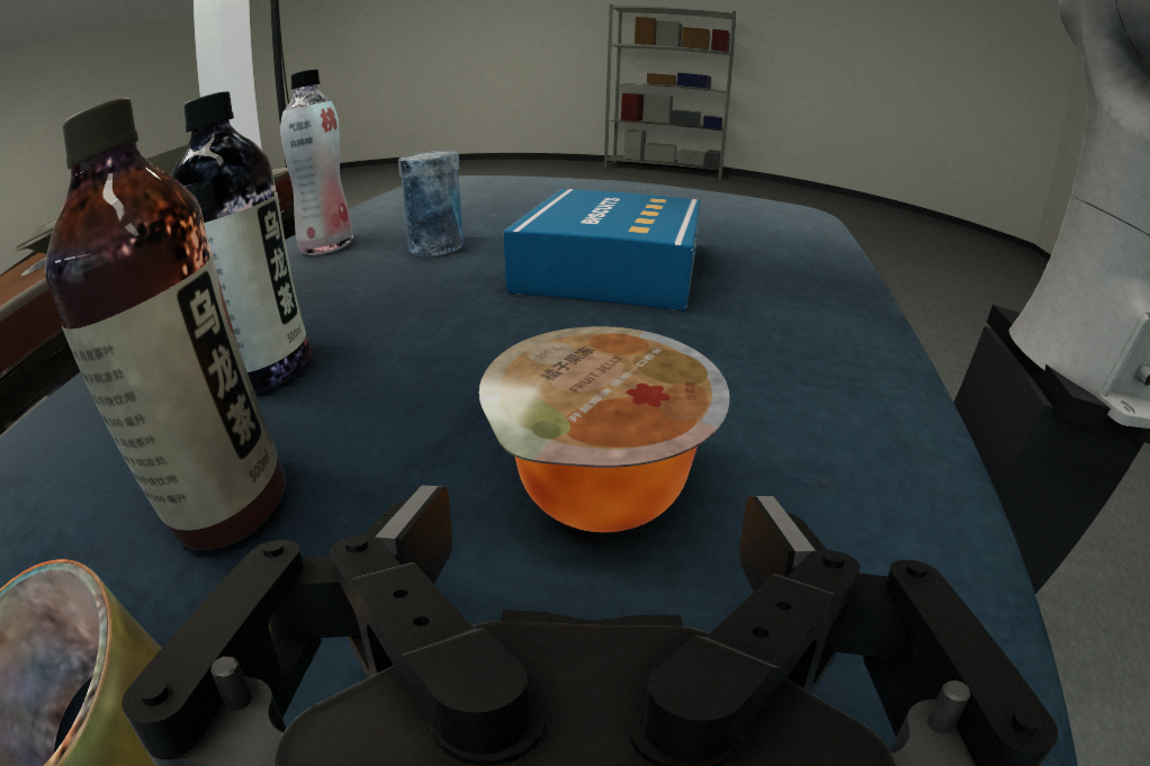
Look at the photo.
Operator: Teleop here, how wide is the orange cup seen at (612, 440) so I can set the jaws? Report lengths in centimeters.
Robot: 8.4 cm
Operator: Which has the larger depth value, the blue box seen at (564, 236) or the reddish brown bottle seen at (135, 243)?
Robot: the blue box
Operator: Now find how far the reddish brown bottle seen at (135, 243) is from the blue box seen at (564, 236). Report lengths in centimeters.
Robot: 28.1 cm
